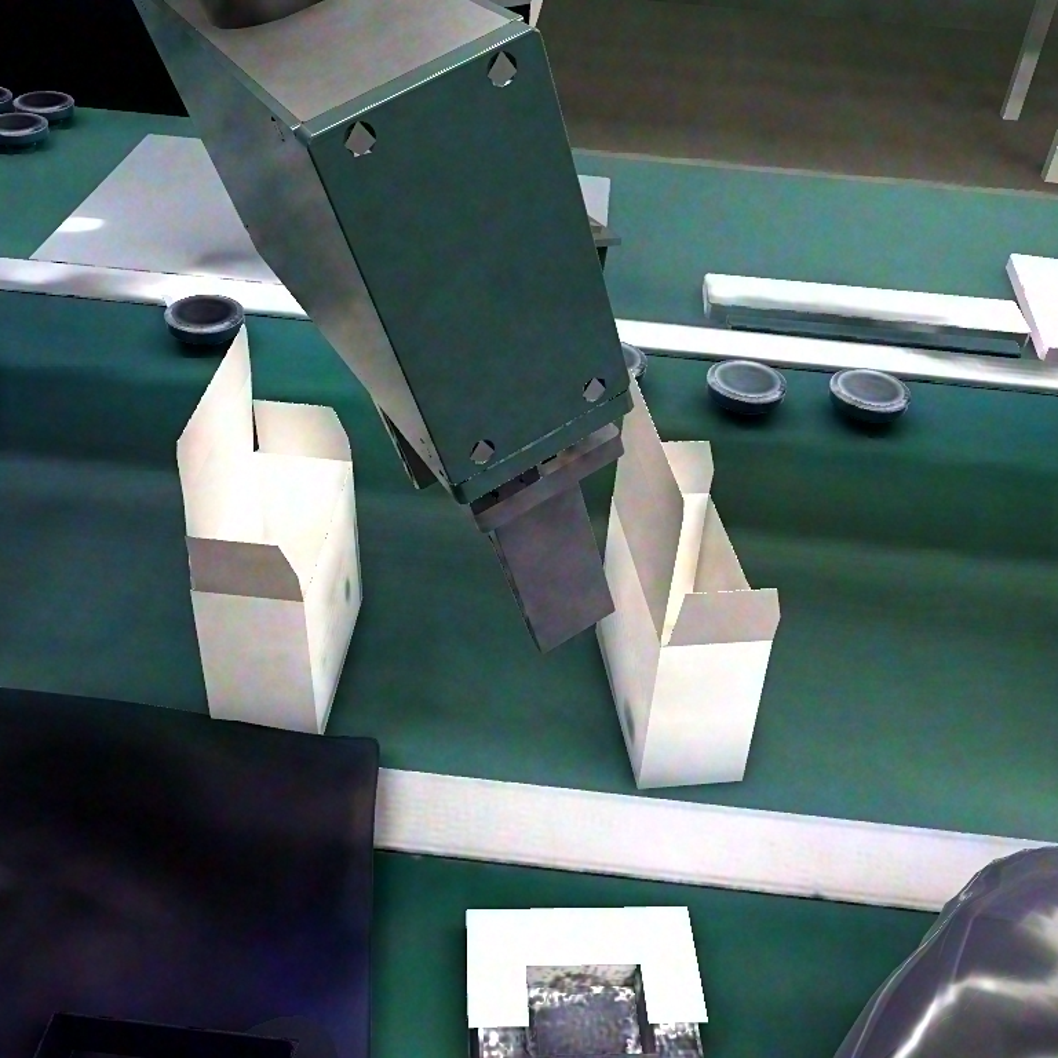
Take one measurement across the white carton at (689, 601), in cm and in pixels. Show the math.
Actual size ≈ 15.9 cm
Opposite edges: (667, 786), (709, 445)
Size in the image = √((709 - 667)² + (786 - 445)²) = 344 px
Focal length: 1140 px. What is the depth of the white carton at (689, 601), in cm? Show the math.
Depth = focal length · actual size / size in the image = 1140 · 15.9 / 344 = 52.7 cm
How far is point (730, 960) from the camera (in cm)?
46.1
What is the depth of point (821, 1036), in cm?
43.8
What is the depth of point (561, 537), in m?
0.289
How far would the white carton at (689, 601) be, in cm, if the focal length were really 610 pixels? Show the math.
Depth = focal length · actual size / size in the image = 610 · 15.9 / 344 = 28.2 cm
